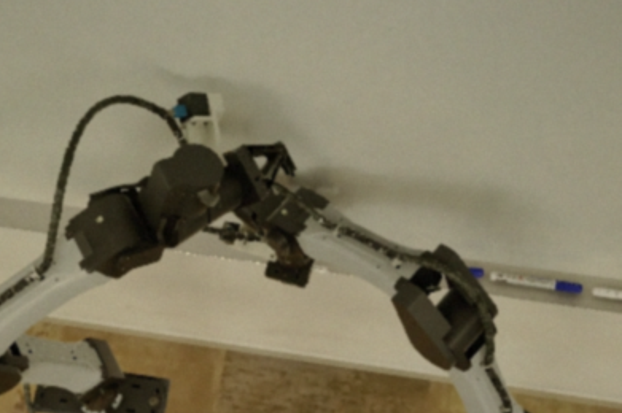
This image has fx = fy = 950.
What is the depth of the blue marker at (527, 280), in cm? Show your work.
True size ≈ 10.9 cm
Opposite edges: (490, 276), (561, 285)
Size in the image = sqrt((561 - 490)^2 + (285 - 276)^2) = 72 px
Depth = focal length * true size / size in the image = 950 * 10.9 / 72 = 143.8 cm
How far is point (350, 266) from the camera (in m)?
1.171
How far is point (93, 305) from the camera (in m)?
2.259
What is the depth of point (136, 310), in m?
2.232
